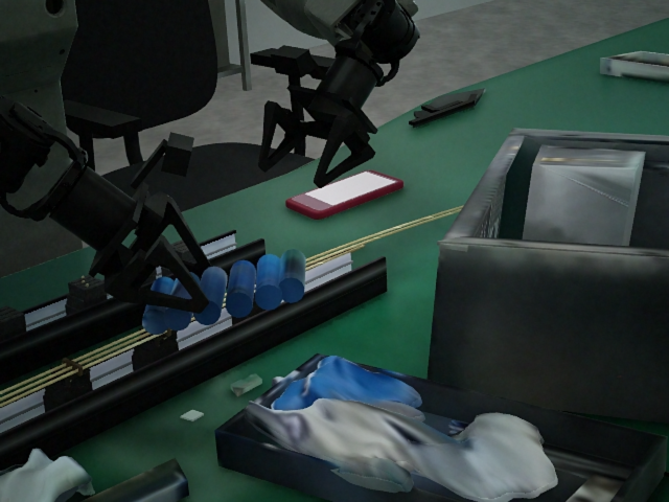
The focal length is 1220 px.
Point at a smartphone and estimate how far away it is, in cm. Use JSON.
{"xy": [381, 184], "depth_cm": 173.8}
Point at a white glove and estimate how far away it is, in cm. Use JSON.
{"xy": [369, 450], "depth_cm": 100.4}
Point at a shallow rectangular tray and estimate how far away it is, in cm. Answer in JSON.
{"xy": [627, 68], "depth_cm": 227.6}
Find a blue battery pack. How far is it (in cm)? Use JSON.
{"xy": [285, 276], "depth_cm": 110.3}
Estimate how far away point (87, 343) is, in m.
1.307
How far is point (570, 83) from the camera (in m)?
2.271
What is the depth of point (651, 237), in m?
1.396
